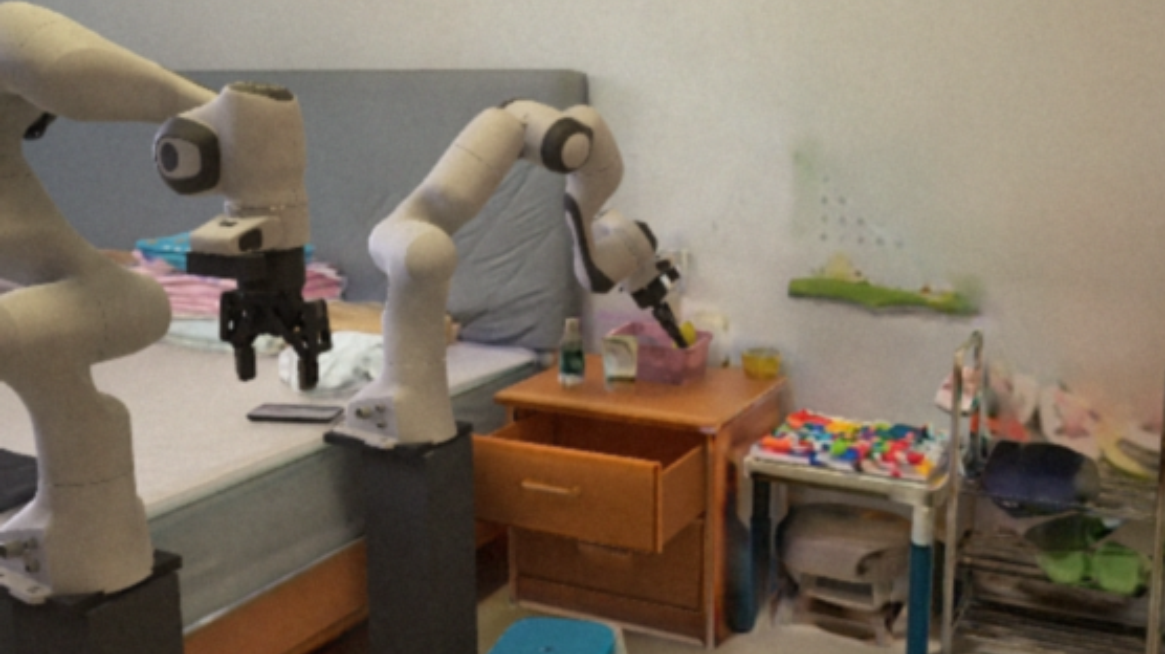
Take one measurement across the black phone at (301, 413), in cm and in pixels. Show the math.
True size ≈ 17.5 cm
Endpoints: (249, 412), (338, 415)
Size in pixels = sqrt((338 - 249)^2 + (415 - 412)^2) = 89 px
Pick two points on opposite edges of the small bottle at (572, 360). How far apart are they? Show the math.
True size ≈ 15.1 cm
Endpoints: (572, 318), (572, 389)
Size in pixels = 389 - 318 = 71 px
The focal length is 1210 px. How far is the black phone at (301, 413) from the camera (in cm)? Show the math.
Distance from the camera = focal length * true size / size in pixels = 1210 * 17.5 / 89 = 237.9 cm
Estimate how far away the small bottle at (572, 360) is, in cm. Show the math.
Distance from the camera = focal length * true size / size in pixels = 1210 * 15.1 / 71 = 257.3 cm
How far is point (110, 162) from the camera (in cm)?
338.9
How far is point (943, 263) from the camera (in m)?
2.537
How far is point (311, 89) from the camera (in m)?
3.070
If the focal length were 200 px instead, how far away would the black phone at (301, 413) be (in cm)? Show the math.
Distance from the camera = focal length * true size / size in pixels = 200 * 17.5 / 89 = 39.3 cm
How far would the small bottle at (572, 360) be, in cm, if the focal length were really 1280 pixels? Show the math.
Distance from the camera = focal length * true size / size in pixels = 1280 * 15.1 / 71 = 272.2 cm
